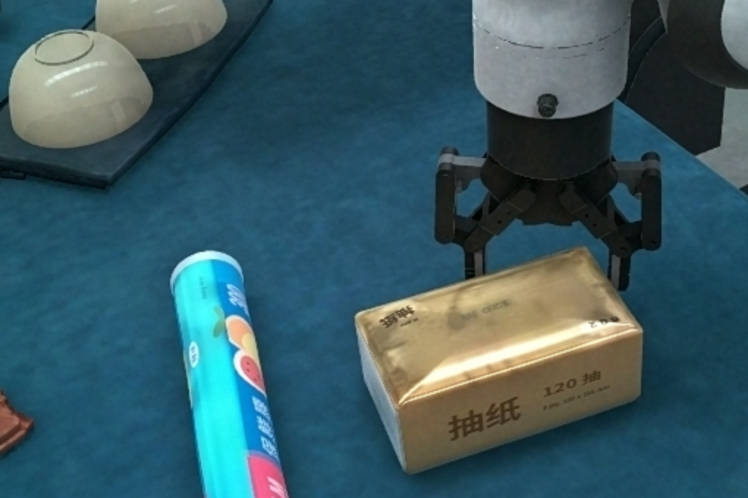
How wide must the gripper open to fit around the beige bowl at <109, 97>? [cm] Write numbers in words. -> eleven centimetres
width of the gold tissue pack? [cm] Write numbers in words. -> eleven centimetres
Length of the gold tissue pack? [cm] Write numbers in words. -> seventeen centimetres
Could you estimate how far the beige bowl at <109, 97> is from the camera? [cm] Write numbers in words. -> one hundred seven centimetres
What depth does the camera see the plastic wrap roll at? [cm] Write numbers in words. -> eighty centimetres
